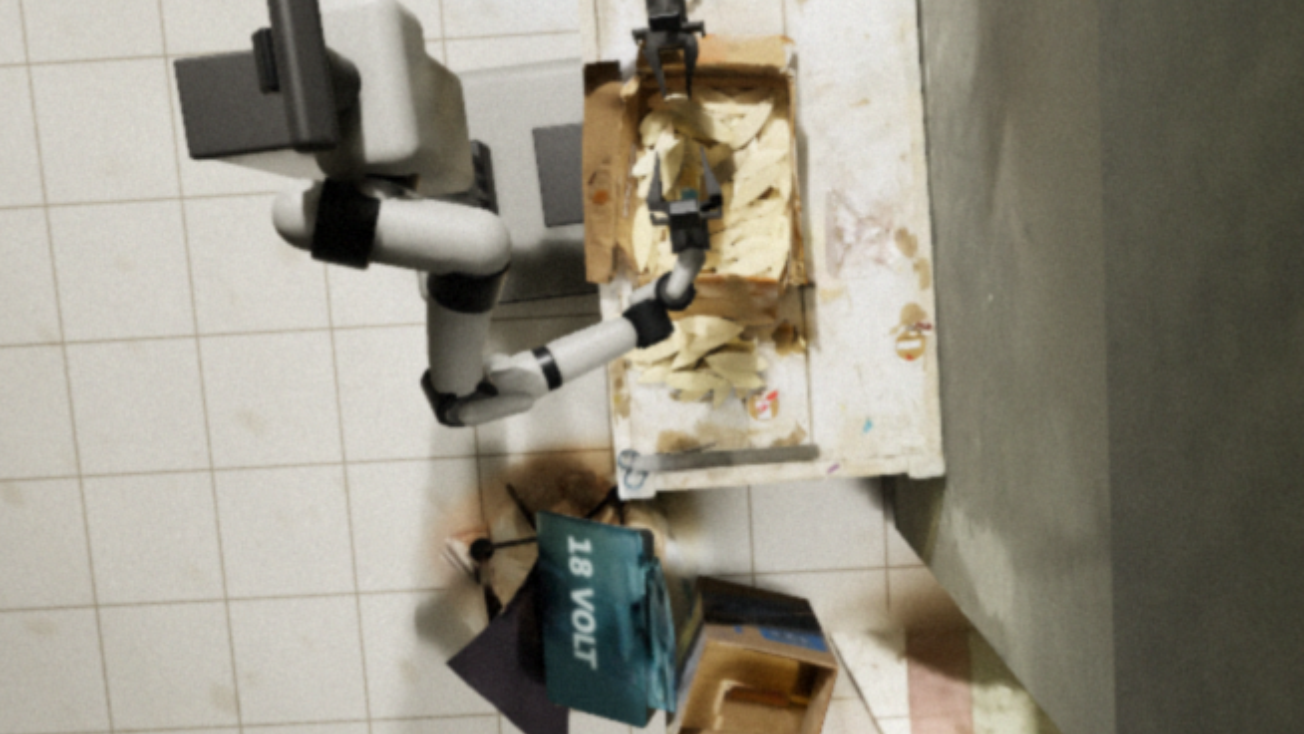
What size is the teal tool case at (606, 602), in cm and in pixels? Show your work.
True size ~ 39.7 cm
Edges: (601, 522), (614, 719)
Size in the image = sqrt((614 - 601)**2 + (719 - 522)**2) = 197 px
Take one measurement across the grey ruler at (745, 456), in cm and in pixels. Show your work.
True size ~ 32.3 cm
Edges: (630, 464), (819, 452)
Size in the image = sqrt((819 - 630)**2 + (464 - 452)**2) = 189 px
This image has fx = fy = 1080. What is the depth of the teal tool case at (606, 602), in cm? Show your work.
Depth = focal length * true size / size in the image = 1080 * 39.7 / 197 = 217.6 cm
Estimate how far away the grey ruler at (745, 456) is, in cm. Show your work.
Depth = focal length * true size / size in the image = 1080 * 32.3 / 189 = 184.6 cm
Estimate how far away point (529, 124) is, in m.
2.195
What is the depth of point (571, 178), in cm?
220.0
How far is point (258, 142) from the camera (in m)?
1.194
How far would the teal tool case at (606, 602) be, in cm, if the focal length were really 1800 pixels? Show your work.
Depth = focal length * true size / size in the image = 1800 * 39.7 / 197 = 362.7 cm
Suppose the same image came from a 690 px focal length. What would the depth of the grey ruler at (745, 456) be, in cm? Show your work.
Depth = focal length * true size / size in the image = 690 * 32.3 / 189 = 117.9 cm
